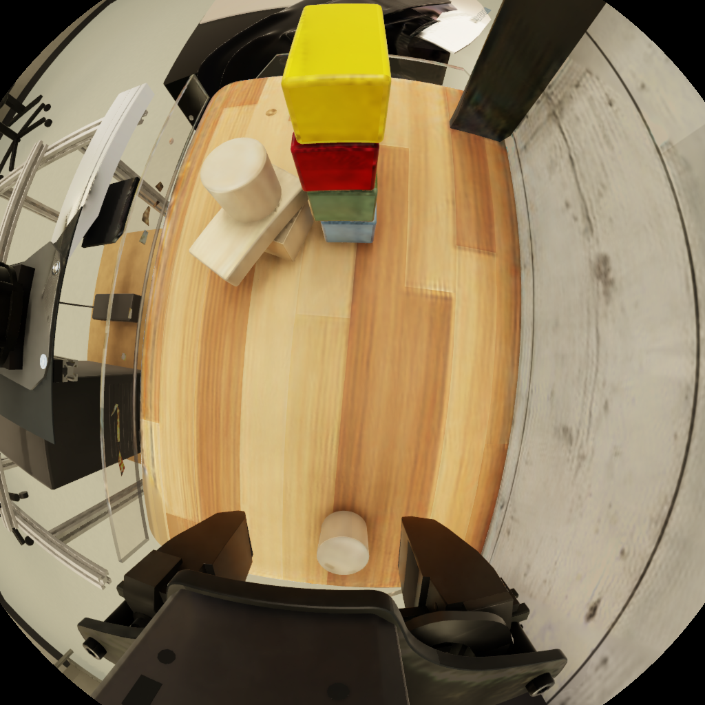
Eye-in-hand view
### Is the wooden cylinder @ [344, 529] or is the spot at pixel [462, 282] the farther one from the camera? Answer in a sentence.
Of the wooden cylinder @ [344, 529] and the spot at pixel [462, 282], the more remote from the camera is the spot at pixel [462, 282].

### What is the distance between the camera and the yellow block @ [327, 37]? Answer in a sentence.
The z-distance from the camera to the yellow block @ [327, 37] is 0.053 meters.

### What margin of depth does the spot at pixel [42, 443] have over the spot at pixel [336, 333]? Answer in a sentence.
The spot at pixel [42, 443] is more remote from the camera than the spot at pixel [336, 333] by 0.063 meters.

### So how far away from us is the flat wooden block @ [239, 241] in this picture? Answer in a sentence.
The distance between the lens and the flat wooden block @ [239, 241] is 0.123 meters.

### Next, the distance between the flat wooden block @ [239, 241] and the wooden cylinder @ [344, 529]. Answer in a sentence.
From the flat wooden block @ [239, 241] to the wooden cylinder @ [344, 529] it is 0.155 meters.

